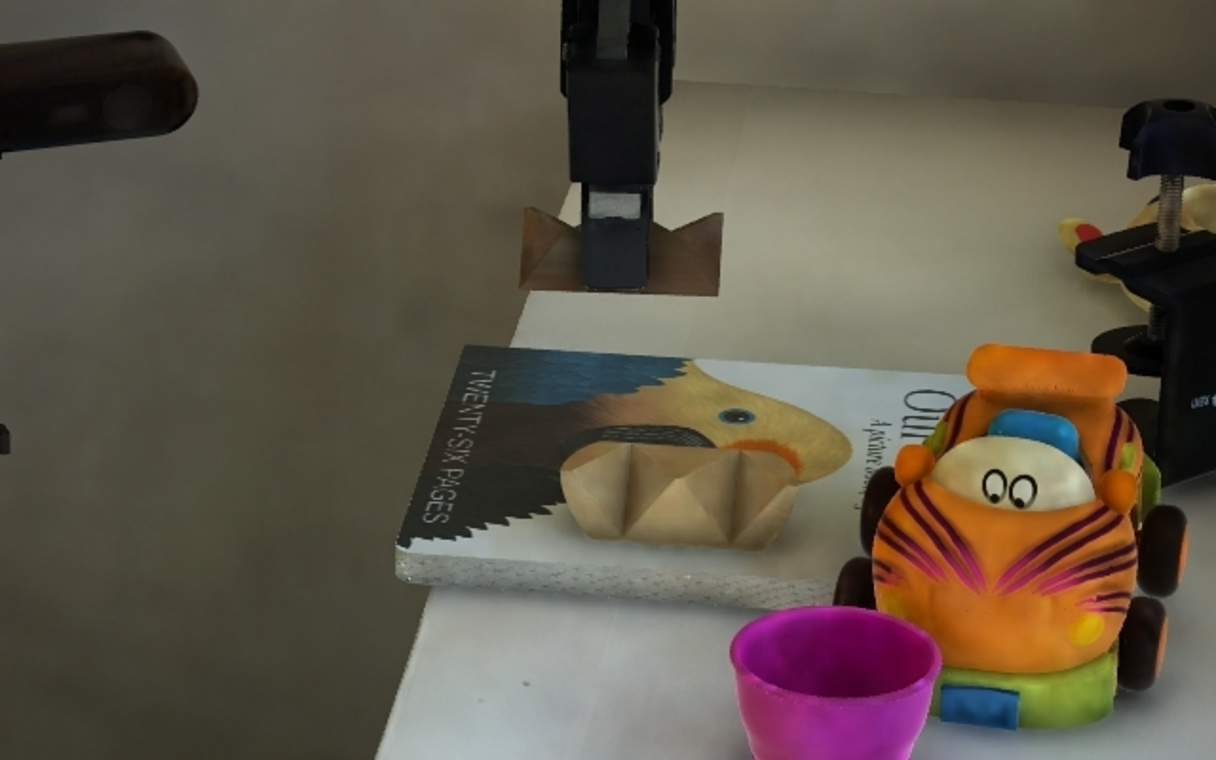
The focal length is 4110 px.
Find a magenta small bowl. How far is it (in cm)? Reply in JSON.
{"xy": [859, 705], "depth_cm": 114.2}
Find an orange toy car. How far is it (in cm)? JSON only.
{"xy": [1028, 479], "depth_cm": 120.7}
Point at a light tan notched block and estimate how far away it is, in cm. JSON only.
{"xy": [692, 502], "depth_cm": 128.2}
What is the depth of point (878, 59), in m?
1.719
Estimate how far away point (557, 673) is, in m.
1.233
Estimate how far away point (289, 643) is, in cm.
185.2
